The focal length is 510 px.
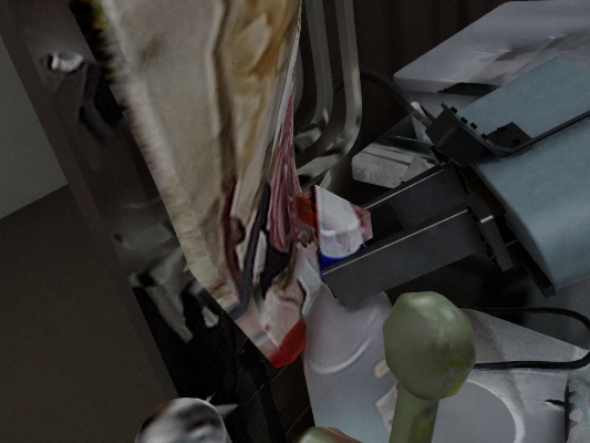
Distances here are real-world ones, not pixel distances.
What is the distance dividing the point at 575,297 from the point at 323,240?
0.437 meters

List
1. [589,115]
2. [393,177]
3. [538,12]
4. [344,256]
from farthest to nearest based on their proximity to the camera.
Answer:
1. [538,12]
2. [393,177]
3. [344,256]
4. [589,115]

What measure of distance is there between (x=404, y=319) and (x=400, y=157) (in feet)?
1.711

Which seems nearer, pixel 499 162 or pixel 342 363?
pixel 499 162

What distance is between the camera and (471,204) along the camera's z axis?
269 millimetres

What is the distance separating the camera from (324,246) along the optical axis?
30.0 cm

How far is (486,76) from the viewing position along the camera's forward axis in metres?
0.595

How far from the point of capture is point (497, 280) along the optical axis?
0.657 meters

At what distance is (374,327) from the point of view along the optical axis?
0.326 metres

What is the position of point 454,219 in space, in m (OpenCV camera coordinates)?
(0.086, -0.001, 0.276)

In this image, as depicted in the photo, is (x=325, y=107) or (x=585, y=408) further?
(x=325, y=107)

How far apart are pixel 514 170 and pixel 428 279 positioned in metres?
0.487

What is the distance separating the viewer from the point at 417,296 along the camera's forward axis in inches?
7.15

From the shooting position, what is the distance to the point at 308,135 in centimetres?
51.4

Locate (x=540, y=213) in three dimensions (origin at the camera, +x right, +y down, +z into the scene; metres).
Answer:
(0.112, -0.004, 0.234)

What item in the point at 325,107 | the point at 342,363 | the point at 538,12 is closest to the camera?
the point at 342,363

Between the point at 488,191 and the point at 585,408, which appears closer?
the point at 488,191

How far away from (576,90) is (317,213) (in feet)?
0.527

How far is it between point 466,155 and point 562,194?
5.5 centimetres

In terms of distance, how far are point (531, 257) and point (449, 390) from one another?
0.113 metres

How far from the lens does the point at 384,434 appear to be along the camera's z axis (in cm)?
36.4

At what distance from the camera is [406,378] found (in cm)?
17.5

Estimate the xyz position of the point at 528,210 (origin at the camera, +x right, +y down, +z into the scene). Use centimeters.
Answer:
(10.9, -0.5, 23.8)
